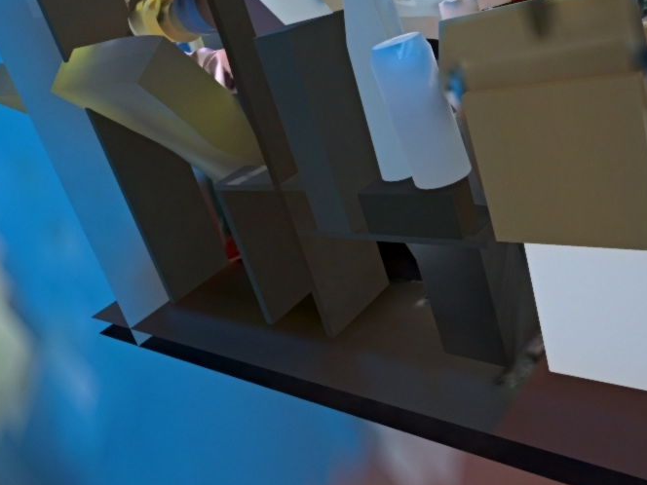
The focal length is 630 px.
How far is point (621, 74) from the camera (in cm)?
67.2
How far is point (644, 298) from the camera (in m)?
0.790
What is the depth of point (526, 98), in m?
0.738
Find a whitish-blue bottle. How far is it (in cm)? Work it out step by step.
Location: (421, 131)
Opposite edges: (394, 37), (444, 185)
Span in the image = √((444 − 394)² + (185 − 37)²) = 156 px
Physical span ≈ 21.7 cm
Distance from the camera = focal length × physical span / span in the image = 630 × 21.7 / 156 = 87.6 cm
